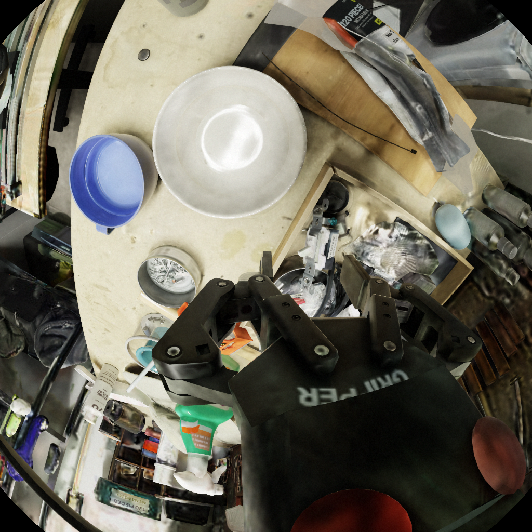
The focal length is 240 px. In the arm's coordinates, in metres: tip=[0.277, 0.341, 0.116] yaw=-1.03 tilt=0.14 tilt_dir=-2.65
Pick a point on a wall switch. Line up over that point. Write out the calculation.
Wall switch: pixel (325, 246)
Where the gripper would land: (291, 204)
Offset right in the picture ≈ 0.036 m
Offset up in the picture ≈ -0.029 m
Picture right, in the arm's axes = (cos(yaw), sin(yaw)) = (cos(-1.03), sin(-1.03)) = (0.515, -0.857)
Picture up, in the arm's axes = (-sin(yaw), cos(yaw)) = (0.857, 0.515)
Move = offset right · picture right + offset up · picture up = 0.036 · (0.515, -0.857) + (-0.029) · (0.857, 0.515) = (-0.006, -0.046) m
Target = tip + move = (0.277, 0.341) + (-0.006, -0.046) = (0.271, 0.295) m
Length of the move = √((-0.006)² + (-0.046)²) = 0.046 m
Already lined up (within 0.02 m)? 0.046 ≥ 0.02, so no
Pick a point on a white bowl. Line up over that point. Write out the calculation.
White bowl: pixel (241, 155)
Where the gripper would land: (291, 204)
Offset right in the picture ≈ -0.058 m
Offset up in the picture ≈ 0.056 m
Picture right, in the arm's axes = (cos(yaw), sin(yaw)) = (cos(-1.03), sin(-1.03)) = (0.515, -0.857)
Picture up, in the arm's axes = (-sin(yaw), cos(yaw)) = (0.857, 0.515)
Move = offset right · picture right + offset up · picture up = -0.058 · (0.515, -0.857) + 0.056 · (0.857, 0.515) = (0.018, 0.079) m
Target = tip + move = (0.277, 0.341) + (0.018, 0.079) = (0.295, 0.420) m
Length of the move = √(0.018² + 0.079²) = 0.081 m
Already lined up (within 0.02 m)? 0.081 ≥ 0.02, so no
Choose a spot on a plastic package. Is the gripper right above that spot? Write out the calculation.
Plastic package: pixel (389, 76)
Where the gripper would land: (291, 204)
Offset right in the picture ≈ 0.080 m
Offset up in the picture ≈ 0.158 m
Picture right, in the arm's axes = (cos(yaw), sin(yaw)) = (cos(-1.03), sin(-1.03)) = (0.515, -0.857)
Picture up, in the arm's axes = (-sin(yaw), cos(yaw)) = (0.857, 0.515)
Move = offset right · picture right + offset up · picture up = 0.080 · (0.515, -0.857) + 0.158 · (0.857, 0.515) = (0.177, 0.013) m
Target = tip + move = (0.277, 0.341) + (0.177, 0.013) = (0.454, 0.354) m
Length of the move = √(0.177² + 0.013²) = 0.177 m
Lined up (within 0.02 m)? 0.177 ≥ 0.02, so no
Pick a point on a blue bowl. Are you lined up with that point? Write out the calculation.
Blue bowl: pixel (121, 187)
Where the gripper would land: (291, 204)
Offset right in the picture ≈ -0.212 m
Offset up in the picture ≈ 0.024 m
Picture right, in the arm's axes = (cos(yaw), sin(yaw)) = (cos(-1.03), sin(-1.03)) = (0.515, -0.857)
Picture up, in the arm's axes = (-sin(yaw), cos(yaw)) = (0.857, 0.515)
Move = offset right · picture right + offset up · picture up = -0.212 · (0.515, -0.857) + 0.024 · (0.857, 0.515) = (-0.089, 0.194) m
Target = tip + move = (0.277, 0.341) + (-0.089, 0.194) = (0.188, 0.535) m
Length of the move = √((-0.089)² + 0.194²) = 0.213 m
Lined up (within 0.02 m)? 0.213 ≥ 0.02, so no
